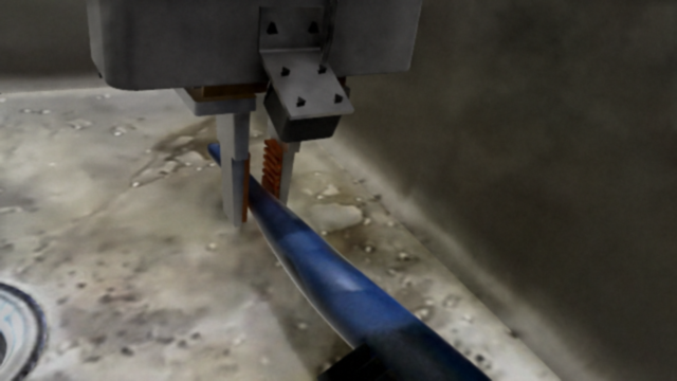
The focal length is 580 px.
Next, the distance between the surface at (513, 119) and the blue handled brush at (328, 285). I need it in mm. 116 mm
closer one? the surface at (646, 207) / the surface at (513, 119) the surface at (646, 207)
Compared with the surface at (102, 270), is the surface at (321, 59) farther from the camera? no
How much more depth does the surface at (28, 73) have than the surface at (61, 314)? I need it in mm. 173 mm
